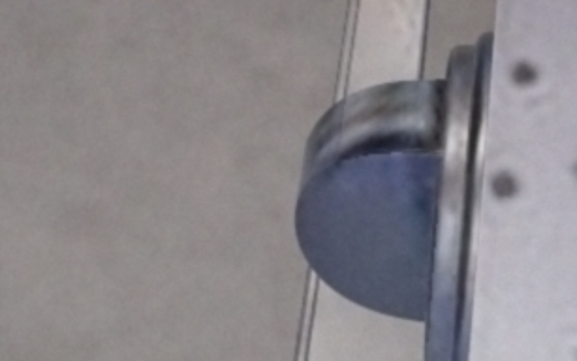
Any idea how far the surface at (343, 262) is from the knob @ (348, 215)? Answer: Close to 14mm.
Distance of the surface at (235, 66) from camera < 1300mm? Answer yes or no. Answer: Yes.
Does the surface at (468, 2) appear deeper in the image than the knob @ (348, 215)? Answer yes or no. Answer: Yes.
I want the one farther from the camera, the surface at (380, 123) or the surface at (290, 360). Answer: The surface at (290, 360), by depth.
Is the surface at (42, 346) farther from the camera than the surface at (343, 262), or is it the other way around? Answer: I'd go with the surface at (42, 346).
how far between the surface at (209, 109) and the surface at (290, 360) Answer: Around 148mm, point to point.
